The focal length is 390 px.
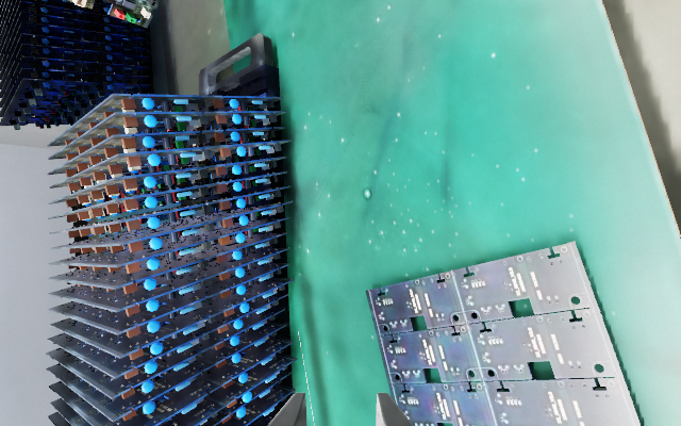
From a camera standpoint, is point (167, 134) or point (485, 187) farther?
point (167, 134)

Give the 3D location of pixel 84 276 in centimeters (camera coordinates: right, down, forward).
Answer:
(-24.9, 6.2, 37.9)

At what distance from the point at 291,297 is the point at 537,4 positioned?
0.343m

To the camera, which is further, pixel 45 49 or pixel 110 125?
pixel 45 49

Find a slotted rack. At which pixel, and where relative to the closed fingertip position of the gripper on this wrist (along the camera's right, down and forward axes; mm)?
(256, 79), offset (-95, -207, 337)

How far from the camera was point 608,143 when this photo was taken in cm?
23.7

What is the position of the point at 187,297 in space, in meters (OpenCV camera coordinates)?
(-0.134, 0.074, 0.343)

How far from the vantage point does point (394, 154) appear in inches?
13.41

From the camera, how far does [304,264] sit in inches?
16.35

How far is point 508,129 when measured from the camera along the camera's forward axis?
0.276 m

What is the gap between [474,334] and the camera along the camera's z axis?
0.280 meters

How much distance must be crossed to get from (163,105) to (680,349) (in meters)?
0.397

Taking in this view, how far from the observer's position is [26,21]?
52.6 cm

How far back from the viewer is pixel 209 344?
0.351 meters

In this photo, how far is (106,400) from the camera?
315 mm

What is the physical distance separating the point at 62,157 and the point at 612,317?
0.513 meters

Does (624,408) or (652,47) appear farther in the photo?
(652,47)

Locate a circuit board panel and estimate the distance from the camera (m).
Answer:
[221, 205], 0.354 m

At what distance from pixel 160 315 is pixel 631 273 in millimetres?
323
